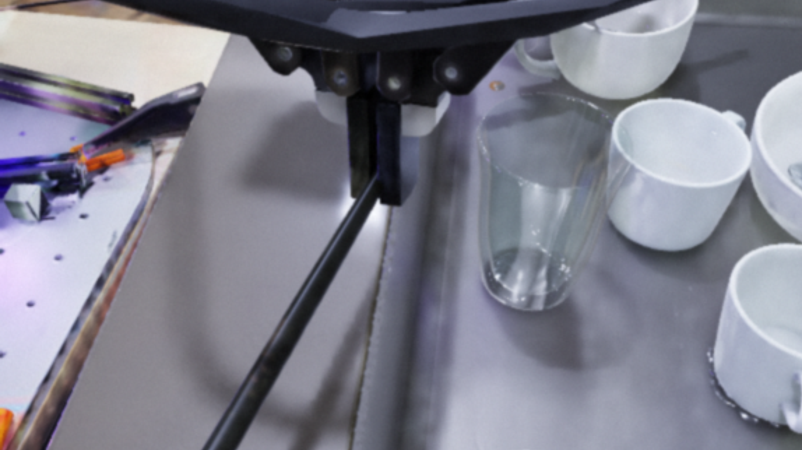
(1) Tell me how long the clear glass at <579, 172> is, end to end.
a) 12.9 cm
b) 6.5 cm
c) 9.2 cm
d) 18.2 cm
Solution: a
(2) Please work out how wide the clear glass at <579, 172> is.
a) 7.8 cm
b) 12.4 cm
Solution: a
